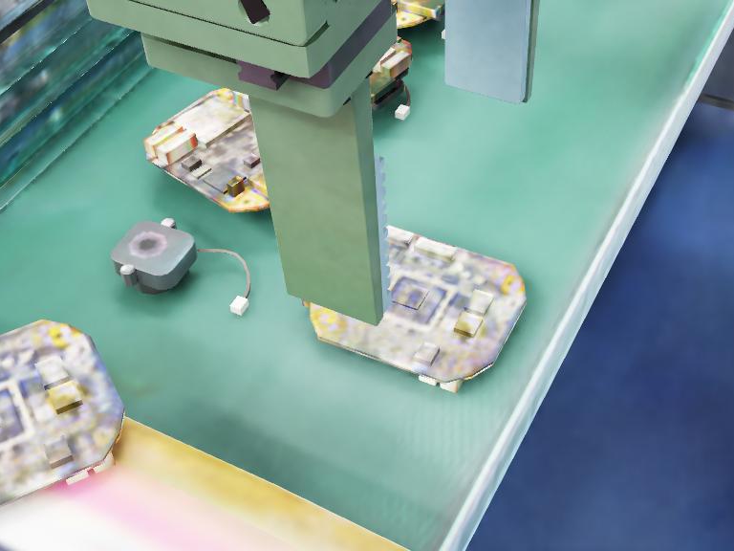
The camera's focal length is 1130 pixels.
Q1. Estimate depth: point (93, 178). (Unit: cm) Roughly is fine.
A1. 38 cm

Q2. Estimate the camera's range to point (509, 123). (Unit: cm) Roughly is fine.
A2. 39 cm

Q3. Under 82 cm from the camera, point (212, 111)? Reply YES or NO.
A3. YES

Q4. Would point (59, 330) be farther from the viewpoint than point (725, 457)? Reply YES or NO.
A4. NO

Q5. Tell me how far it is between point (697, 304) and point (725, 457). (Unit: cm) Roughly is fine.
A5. 22 cm

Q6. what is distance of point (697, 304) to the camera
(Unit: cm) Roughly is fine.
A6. 139 cm

